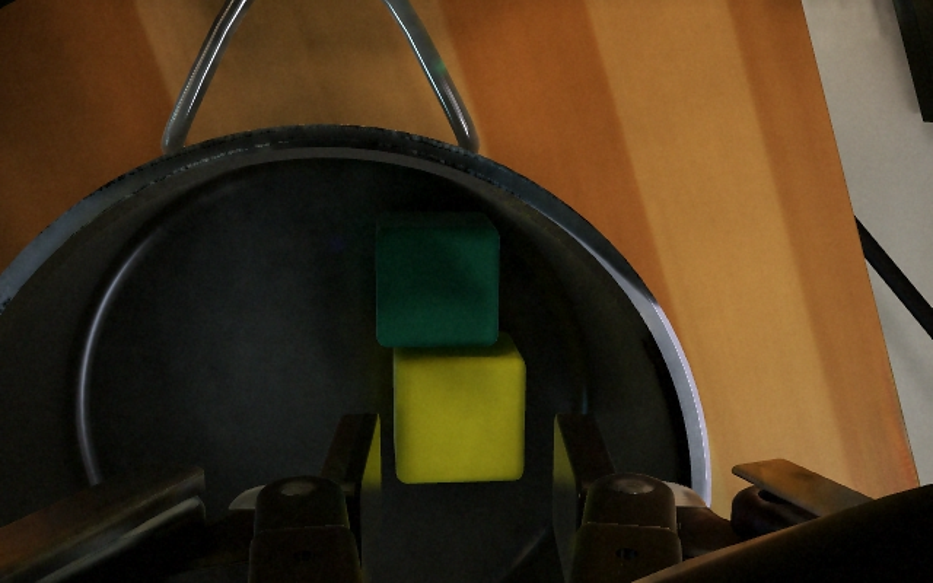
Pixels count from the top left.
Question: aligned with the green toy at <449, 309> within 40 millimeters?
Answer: yes

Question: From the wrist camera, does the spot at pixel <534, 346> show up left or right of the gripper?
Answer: Right, as far as I can tell.

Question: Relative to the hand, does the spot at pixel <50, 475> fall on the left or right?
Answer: That's left.

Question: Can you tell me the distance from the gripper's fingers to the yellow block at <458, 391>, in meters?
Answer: Roughly 0.021 meters.

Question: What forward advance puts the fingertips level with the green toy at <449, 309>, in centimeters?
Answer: 2.0 centimeters along the approach axis.

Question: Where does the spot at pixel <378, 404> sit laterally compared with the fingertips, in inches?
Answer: My estimate is 0.8 inches left.

